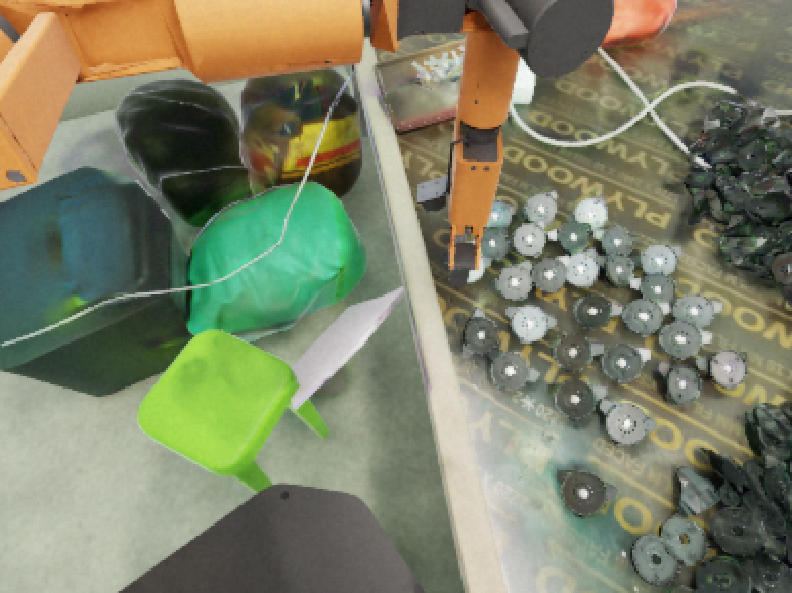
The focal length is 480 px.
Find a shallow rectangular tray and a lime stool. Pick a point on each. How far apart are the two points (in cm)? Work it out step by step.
Shallow rectangular tray: at (400, 105), depth ≈ 78.3 cm
Lime stool: at (230, 409), depth ≈ 83.7 cm
Offset in the image plane ≈ 59.4 cm
Depth offset = 83.7 − 78.3 = 5.4 cm
Distance = √(offset in the image plane² + depth offset²) = √(59.4² + 5.4²) = 59.6 cm
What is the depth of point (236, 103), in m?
1.892
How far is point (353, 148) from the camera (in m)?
1.507
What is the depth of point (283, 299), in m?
1.174
